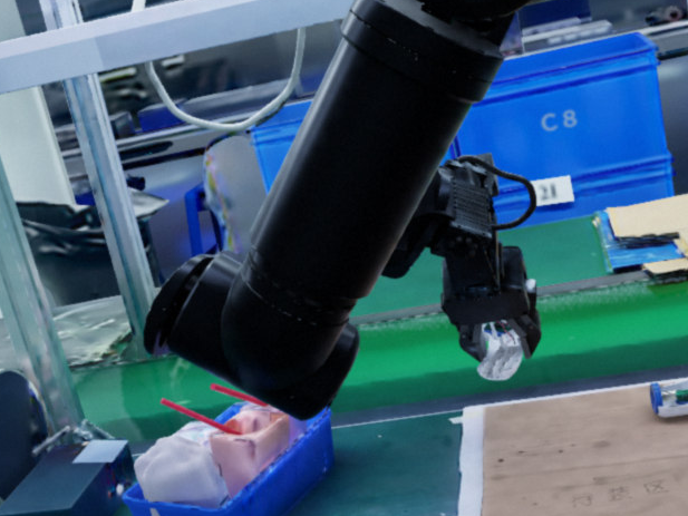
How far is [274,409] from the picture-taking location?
1036mm

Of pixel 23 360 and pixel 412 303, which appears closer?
pixel 23 360

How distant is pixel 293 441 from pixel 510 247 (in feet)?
0.941

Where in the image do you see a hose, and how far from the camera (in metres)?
(260, 113), 1.445 metres

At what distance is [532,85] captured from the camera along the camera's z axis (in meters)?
2.662

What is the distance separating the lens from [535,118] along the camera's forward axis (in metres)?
2.688

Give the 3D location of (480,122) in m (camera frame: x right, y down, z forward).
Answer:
(0.356, -0.356, 2.707)

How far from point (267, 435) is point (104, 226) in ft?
2.090

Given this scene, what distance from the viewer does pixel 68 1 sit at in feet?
4.702

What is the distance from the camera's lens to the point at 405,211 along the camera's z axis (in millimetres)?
606

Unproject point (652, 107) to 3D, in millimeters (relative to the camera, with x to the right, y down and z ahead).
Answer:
(787, -383, 2646)

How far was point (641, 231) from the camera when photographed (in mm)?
1557

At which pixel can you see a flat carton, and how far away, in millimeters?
[682, 266], 1417 millimeters

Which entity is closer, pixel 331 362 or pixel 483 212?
pixel 331 362

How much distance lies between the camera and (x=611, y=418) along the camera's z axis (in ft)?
3.435

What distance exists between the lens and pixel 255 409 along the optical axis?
1.048 metres

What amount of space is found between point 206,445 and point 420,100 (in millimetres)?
574

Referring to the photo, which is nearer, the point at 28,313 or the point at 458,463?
the point at 458,463

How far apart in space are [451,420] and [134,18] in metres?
0.558
